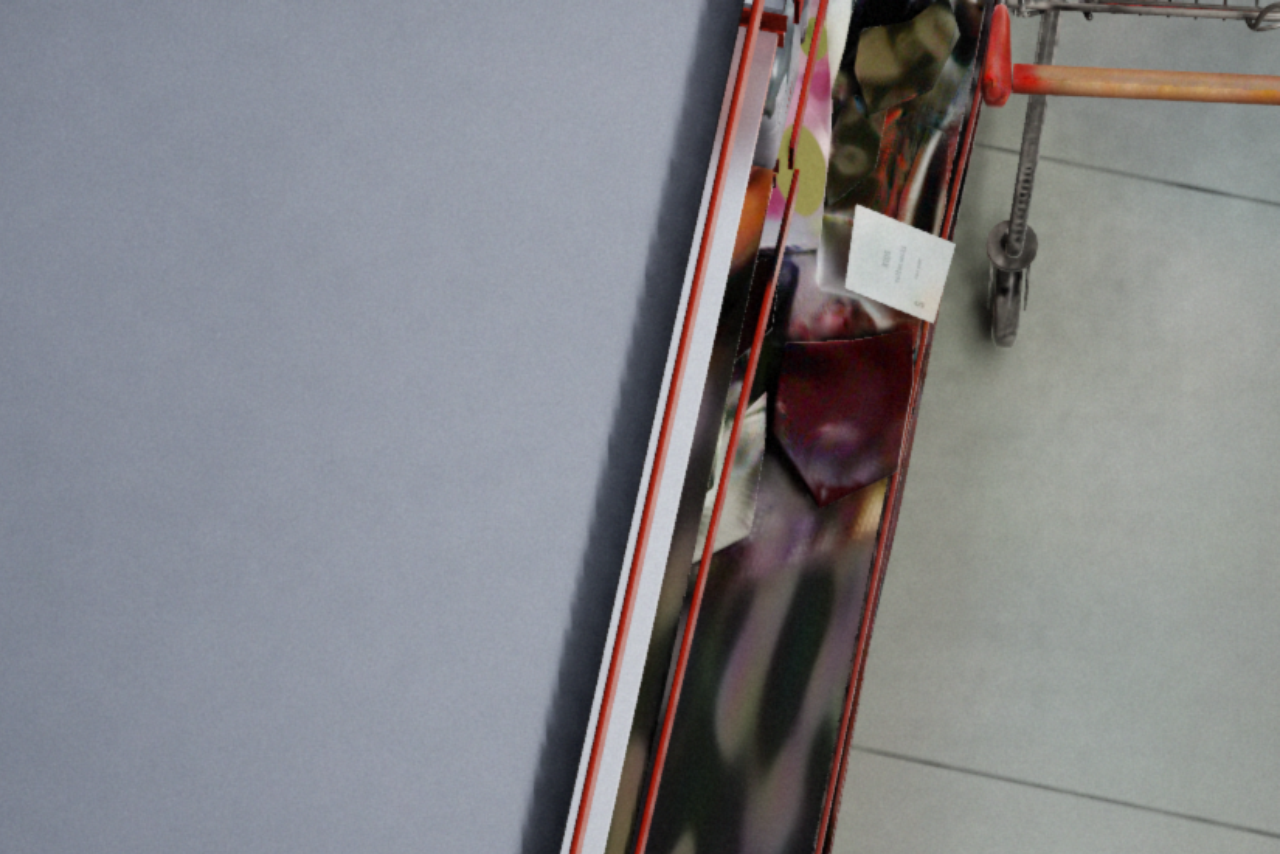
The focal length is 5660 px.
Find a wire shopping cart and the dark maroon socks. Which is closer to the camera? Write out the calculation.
Wire shopping cart: at (1017, 241), depth ≈ 518.7 cm
Dark maroon socks: at (838, 393), depth ≈ 449.3 cm
Comparison: 449.3 < 518.7
Closer to the camera: dark maroon socks
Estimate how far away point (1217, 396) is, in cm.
532.8
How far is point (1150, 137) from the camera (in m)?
5.397
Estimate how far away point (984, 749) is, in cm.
524.9
